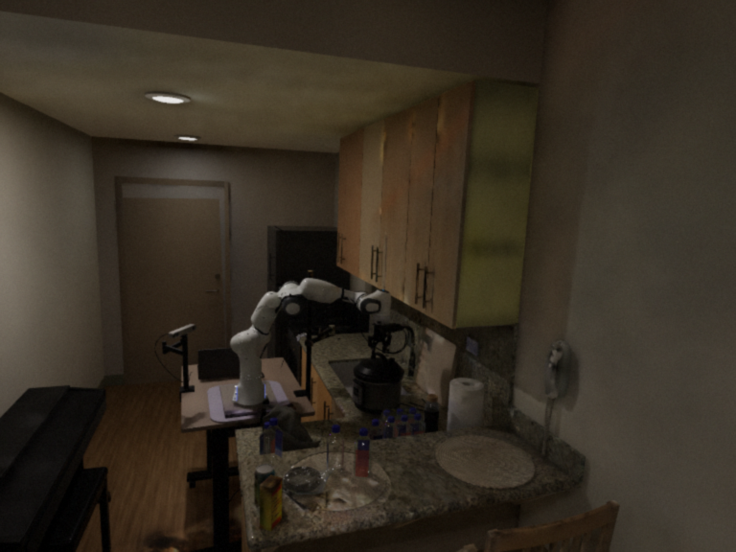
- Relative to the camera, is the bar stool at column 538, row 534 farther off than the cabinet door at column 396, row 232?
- No
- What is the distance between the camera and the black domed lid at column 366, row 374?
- 2.45 meters
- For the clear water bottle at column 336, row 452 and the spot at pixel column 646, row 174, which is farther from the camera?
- The clear water bottle at column 336, row 452
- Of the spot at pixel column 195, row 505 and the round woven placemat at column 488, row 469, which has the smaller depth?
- The round woven placemat at column 488, row 469
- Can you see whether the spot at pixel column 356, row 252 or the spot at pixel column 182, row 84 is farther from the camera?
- The spot at pixel column 356, row 252
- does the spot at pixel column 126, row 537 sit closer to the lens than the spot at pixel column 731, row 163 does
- No
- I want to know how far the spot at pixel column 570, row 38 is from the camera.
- 1.77 meters
